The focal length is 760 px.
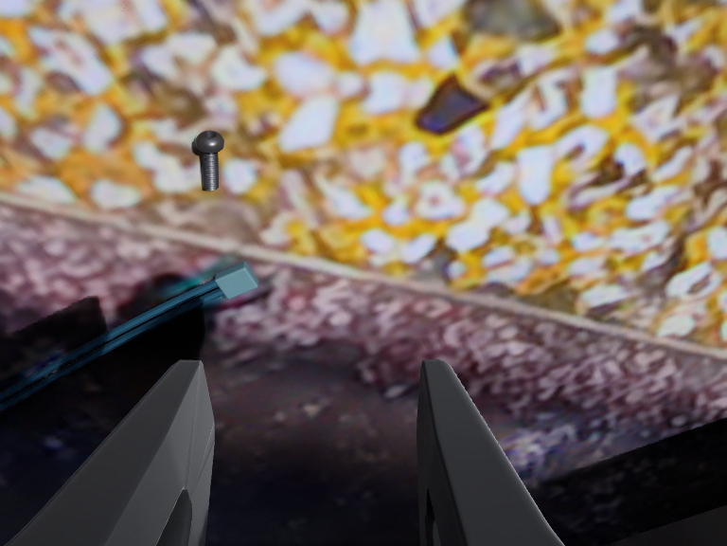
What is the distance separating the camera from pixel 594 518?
31.0 centimetres

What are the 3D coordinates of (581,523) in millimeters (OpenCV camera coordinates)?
(90, 103, 312)

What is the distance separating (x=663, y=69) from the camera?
0.19 metres

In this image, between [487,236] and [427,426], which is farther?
[487,236]

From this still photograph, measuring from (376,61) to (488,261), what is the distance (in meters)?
0.07

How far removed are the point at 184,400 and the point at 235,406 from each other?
172mm

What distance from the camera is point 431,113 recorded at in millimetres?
195

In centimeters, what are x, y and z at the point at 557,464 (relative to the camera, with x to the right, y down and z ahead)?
(7.3, 7.3, 28.7)

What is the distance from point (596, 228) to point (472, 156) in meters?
0.05

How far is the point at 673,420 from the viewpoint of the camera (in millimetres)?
278

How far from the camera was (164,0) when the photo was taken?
0.17m

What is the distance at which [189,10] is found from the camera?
0.567 feet

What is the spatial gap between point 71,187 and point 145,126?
27mm

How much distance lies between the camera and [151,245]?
0.21 m

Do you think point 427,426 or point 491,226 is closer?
point 427,426

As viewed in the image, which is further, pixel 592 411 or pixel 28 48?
pixel 592 411

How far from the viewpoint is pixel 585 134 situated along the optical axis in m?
0.20
